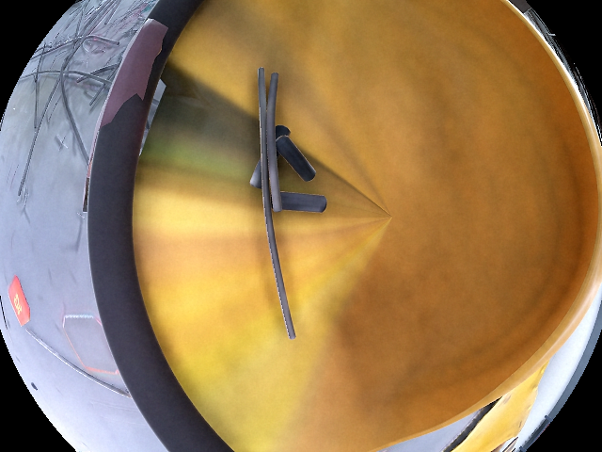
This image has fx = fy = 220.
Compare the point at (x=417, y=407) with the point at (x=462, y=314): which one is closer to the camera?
I'd say the point at (x=417, y=407).
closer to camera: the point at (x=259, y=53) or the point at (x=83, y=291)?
That's the point at (x=259, y=53).
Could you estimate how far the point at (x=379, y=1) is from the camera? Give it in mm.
The camera is 67 mm from the point at (x=379, y=1).
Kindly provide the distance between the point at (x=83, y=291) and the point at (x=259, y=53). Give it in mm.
That's roughly 208 mm.
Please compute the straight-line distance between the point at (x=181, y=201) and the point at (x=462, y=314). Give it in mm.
Straight line: 150 mm.
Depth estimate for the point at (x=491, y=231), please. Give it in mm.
About 88 mm.
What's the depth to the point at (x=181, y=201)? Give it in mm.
Estimated at 90 mm.
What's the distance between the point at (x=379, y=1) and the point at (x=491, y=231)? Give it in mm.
About 138 mm, straight-line.
